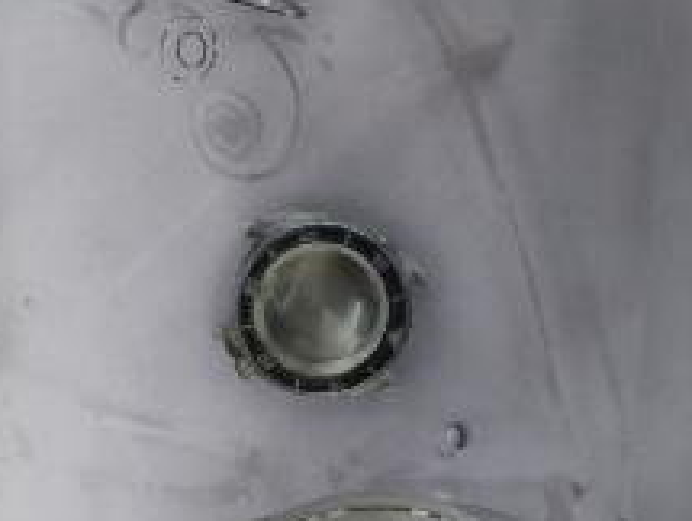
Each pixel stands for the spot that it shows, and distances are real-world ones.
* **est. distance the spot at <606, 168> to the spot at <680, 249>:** 25 millimeters
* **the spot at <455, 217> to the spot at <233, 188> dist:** 50 millimeters
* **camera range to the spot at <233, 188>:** 192 millimeters
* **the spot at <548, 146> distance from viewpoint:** 196 millimeters
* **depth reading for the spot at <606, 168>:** 198 millimeters
